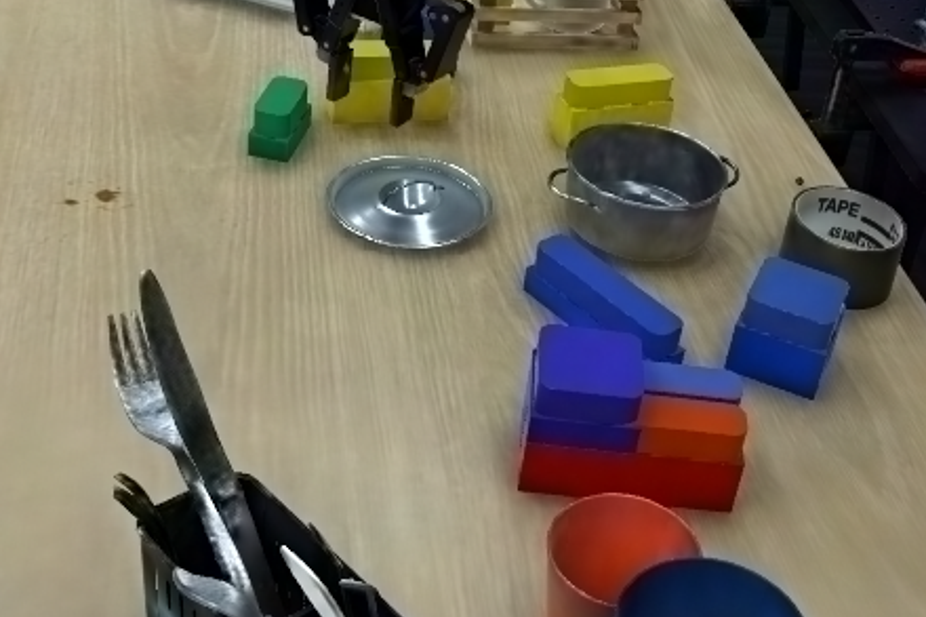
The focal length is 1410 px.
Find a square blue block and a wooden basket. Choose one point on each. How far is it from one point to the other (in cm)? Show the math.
Square blue block: pixel (771, 316), depth ≈ 91.0 cm
Wooden basket: pixel (630, 13), depth ≈ 129.5 cm
Difference across the image ≈ 27.9 cm
Depth difference = 129.5 − 91.0 = 38.5 cm
Distance = √(difference across the image² + depth difference²) = √(27.9² + 38.5²) = 47.5 cm
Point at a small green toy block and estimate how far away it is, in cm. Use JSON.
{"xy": [274, 135], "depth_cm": 105.5}
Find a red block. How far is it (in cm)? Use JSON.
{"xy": [691, 470], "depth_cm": 80.8}
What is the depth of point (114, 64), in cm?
114.4
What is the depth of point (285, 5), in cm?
125.8
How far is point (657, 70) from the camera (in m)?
1.16
